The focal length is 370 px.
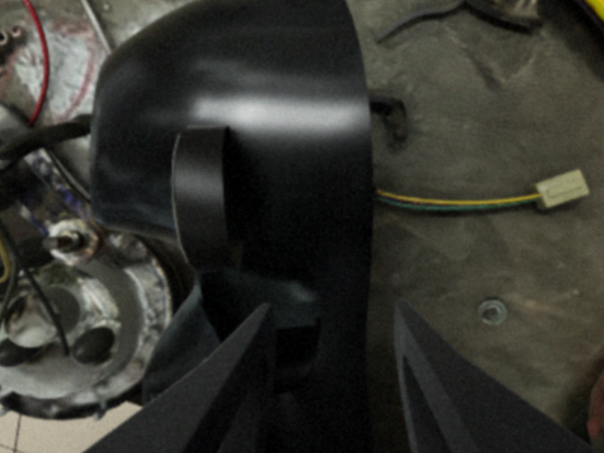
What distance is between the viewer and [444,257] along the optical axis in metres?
0.206

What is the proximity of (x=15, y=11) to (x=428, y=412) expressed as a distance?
0.286 metres

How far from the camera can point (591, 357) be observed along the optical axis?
0.667 ft

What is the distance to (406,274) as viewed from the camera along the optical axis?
21.3cm

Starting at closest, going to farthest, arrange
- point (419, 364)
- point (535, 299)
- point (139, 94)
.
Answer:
point (419, 364), point (139, 94), point (535, 299)

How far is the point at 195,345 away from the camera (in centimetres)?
14.5

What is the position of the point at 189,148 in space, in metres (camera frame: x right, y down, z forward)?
(-0.024, -0.017, 0.081)

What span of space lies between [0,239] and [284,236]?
0.495 feet

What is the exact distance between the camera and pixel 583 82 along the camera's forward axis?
17.3 cm

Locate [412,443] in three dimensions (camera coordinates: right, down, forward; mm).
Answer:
(27, 52, 89)

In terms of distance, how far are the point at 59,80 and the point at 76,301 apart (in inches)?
5.06

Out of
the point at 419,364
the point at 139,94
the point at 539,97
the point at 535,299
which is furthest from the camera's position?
the point at 535,299

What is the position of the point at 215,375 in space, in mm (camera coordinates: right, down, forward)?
(-16, 27, 71)

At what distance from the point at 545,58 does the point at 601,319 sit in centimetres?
14.8

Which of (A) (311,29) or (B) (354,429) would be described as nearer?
(A) (311,29)

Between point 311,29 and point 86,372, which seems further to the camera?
point 86,372

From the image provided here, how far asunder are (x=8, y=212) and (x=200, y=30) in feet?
0.540

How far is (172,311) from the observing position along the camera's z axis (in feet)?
0.715

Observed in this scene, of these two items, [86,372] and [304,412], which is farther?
[86,372]

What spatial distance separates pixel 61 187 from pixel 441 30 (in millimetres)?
217

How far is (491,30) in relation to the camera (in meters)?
0.176

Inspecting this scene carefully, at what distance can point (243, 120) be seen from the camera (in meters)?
0.095

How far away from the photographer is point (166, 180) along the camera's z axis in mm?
103
